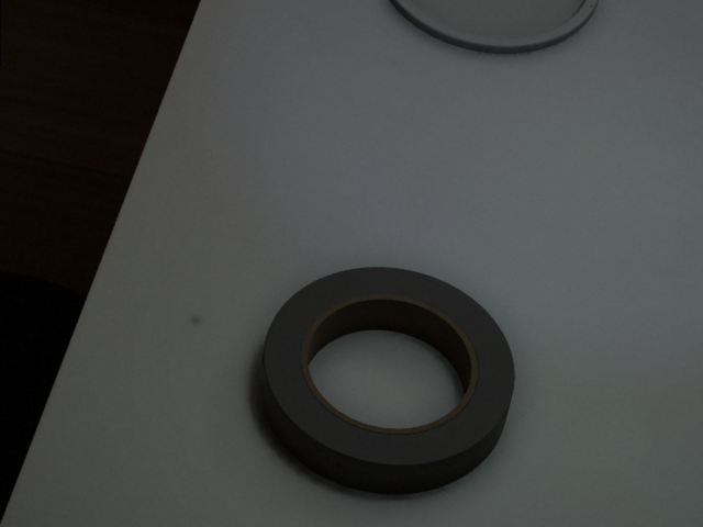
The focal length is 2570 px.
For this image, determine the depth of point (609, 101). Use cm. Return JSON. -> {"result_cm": 109.5}
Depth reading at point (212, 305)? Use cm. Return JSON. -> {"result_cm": 99.7}
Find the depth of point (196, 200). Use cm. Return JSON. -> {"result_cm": 103.2}
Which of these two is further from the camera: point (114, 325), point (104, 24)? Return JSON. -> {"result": "point (104, 24)"}
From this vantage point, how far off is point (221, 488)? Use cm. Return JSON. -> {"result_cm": 94.1}
